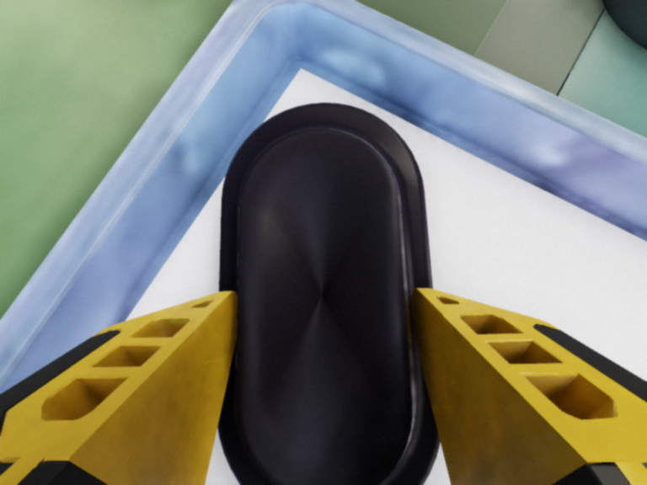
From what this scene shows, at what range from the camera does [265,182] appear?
0.096 metres

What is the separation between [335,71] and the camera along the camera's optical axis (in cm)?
14.2

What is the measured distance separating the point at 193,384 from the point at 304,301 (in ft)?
0.140

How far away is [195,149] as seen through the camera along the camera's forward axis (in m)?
0.121

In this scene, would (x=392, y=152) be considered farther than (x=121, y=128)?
No

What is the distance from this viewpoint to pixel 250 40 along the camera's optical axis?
11.8cm

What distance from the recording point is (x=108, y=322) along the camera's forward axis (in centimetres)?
12.5

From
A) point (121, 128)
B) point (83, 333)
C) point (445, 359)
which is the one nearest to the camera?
point (445, 359)

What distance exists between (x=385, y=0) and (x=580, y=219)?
0.165 m

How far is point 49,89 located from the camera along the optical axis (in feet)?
0.490

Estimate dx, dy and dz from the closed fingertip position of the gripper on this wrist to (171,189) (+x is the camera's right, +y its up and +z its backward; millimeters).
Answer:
(-71, 46, -22)

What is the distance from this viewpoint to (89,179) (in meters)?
0.142

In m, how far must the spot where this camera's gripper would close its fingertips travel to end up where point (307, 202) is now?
0.037

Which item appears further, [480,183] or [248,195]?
[480,183]

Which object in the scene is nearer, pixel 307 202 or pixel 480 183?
pixel 307 202

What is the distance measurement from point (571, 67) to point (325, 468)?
0.233m

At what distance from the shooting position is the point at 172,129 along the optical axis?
109 mm

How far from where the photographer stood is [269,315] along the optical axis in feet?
0.298

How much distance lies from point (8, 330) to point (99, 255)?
4.1 centimetres

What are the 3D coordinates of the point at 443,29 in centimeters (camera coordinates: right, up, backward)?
(7.1, 12.6, -15.2)

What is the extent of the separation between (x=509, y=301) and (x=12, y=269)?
25.4cm

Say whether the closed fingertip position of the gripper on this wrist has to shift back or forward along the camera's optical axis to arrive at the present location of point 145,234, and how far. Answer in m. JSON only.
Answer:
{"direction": "forward", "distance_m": 0.021}

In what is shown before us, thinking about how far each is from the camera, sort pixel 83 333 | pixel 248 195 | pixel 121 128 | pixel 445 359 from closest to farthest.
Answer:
pixel 445 359 → pixel 248 195 → pixel 83 333 → pixel 121 128

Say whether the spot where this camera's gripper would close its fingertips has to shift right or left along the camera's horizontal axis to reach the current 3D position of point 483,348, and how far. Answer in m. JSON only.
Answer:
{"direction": "right", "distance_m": 0.036}

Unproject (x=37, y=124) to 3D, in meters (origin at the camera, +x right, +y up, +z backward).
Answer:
(-0.163, 0.067, -0.146)

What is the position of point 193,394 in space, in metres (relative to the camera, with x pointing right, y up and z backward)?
(-0.034, -0.040, -0.068)

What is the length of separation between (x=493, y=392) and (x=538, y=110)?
11.6 centimetres
